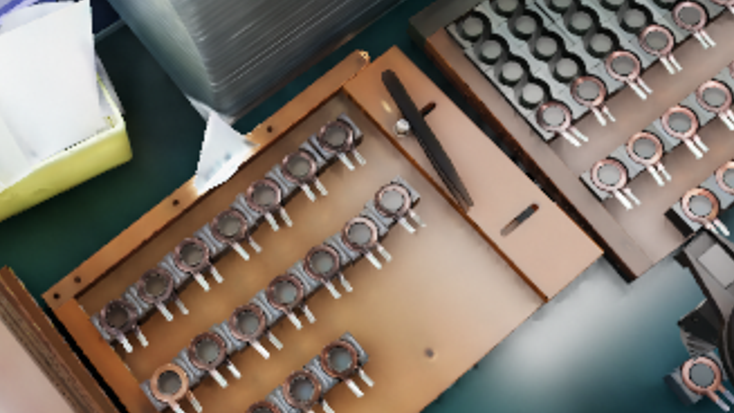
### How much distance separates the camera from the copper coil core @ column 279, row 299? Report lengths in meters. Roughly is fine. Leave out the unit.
0.57

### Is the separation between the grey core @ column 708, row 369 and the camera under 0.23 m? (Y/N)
N.

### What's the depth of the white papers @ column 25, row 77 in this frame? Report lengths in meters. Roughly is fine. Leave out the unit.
0.57

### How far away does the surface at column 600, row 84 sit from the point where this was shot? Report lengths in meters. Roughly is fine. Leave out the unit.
0.63

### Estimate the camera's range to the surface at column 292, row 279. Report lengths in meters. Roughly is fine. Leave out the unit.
0.57

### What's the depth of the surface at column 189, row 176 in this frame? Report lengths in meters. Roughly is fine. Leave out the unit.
0.62

